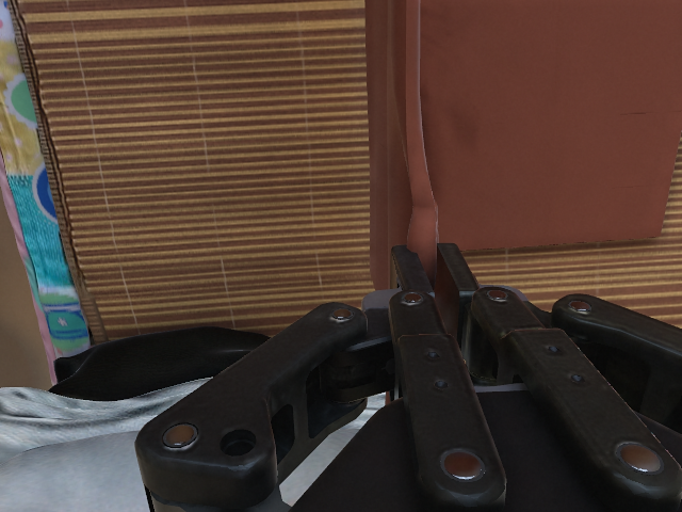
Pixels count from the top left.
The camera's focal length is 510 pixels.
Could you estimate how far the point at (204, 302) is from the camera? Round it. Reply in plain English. Estimated at 46 centimeters.
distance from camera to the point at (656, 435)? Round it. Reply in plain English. Looks like 8 centimeters.
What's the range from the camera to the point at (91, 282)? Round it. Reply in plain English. Its depth is about 44 centimeters.
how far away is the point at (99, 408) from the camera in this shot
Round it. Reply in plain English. About 37 centimeters.
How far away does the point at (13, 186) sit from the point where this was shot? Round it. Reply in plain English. 42 centimeters, roughly.
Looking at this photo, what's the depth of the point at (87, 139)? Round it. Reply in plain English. That's 41 centimeters.
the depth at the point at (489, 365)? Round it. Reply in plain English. It's roughly 13 centimeters from the lens.
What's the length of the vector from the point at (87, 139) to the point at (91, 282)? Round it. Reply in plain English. The distance is about 12 centimeters.
